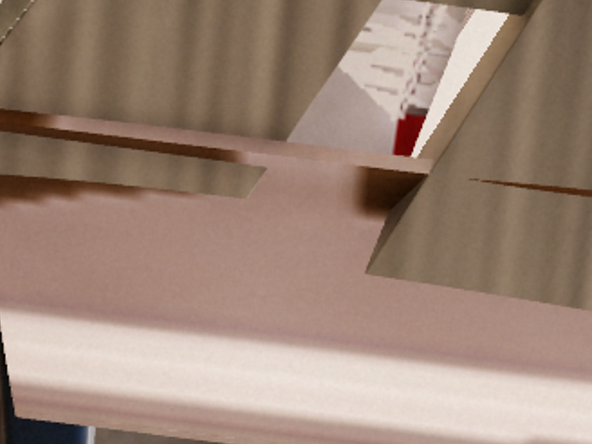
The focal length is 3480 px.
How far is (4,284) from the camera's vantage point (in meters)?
1.19

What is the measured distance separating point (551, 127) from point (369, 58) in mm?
109

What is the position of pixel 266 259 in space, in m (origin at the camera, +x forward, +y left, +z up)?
(1.144, 0.010, -0.012)

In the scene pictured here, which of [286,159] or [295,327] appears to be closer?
[286,159]

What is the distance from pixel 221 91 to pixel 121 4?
4.1 centimetres

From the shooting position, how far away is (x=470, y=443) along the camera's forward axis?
4.104 feet

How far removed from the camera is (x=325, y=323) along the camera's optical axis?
3.874ft

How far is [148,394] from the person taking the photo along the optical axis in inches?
49.26

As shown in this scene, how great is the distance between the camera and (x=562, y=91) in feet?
3.50

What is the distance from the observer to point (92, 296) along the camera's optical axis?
3.894 feet

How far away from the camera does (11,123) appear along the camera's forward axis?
1.09 m

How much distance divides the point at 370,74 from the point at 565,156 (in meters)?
0.11

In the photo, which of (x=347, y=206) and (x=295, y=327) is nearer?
(x=347, y=206)

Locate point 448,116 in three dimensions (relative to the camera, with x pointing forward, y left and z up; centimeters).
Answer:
(109.2, -4.8, 3.3)

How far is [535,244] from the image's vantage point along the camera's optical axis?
1.08 m

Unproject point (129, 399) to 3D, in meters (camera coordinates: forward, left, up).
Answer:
(1.258, 0.060, -0.064)

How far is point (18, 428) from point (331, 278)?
416 millimetres

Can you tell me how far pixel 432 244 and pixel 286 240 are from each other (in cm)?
6.3

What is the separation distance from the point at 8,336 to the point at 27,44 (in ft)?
0.57

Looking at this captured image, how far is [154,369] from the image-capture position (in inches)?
48.49

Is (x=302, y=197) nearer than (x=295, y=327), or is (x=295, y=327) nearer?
(x=302, y=197)
